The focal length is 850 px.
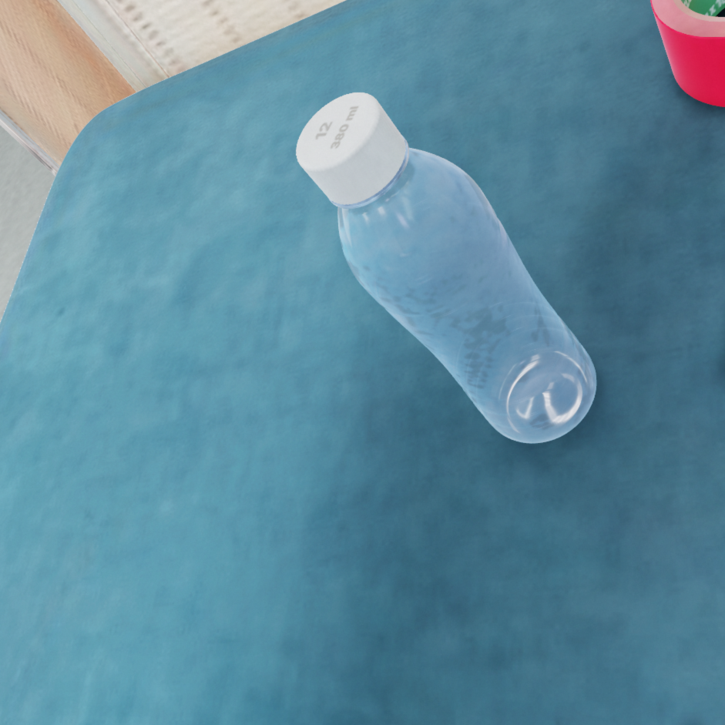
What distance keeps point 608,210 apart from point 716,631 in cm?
22.1

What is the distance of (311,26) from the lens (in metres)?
0.700

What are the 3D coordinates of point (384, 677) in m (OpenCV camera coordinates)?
(0.010, 0.141, 0.376)

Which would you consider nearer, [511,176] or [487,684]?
[487,684]

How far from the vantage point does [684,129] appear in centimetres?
44.4

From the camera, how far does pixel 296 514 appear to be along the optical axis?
1.482ft

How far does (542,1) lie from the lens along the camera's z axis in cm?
55.9

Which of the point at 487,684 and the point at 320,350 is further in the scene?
the point at 320,350

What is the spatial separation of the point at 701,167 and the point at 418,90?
0.220m

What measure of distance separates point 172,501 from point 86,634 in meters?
0.089

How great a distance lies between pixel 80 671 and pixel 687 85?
45.7 centimetres

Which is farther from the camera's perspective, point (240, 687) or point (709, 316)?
point (240, 687)

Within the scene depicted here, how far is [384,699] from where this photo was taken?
1.218 ft

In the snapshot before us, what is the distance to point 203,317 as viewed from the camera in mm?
583

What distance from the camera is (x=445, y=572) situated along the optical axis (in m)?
0.387

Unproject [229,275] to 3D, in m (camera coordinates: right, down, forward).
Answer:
(-0.091, -0.059, 0.590)

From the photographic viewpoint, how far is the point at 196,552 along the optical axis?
1.562 feet
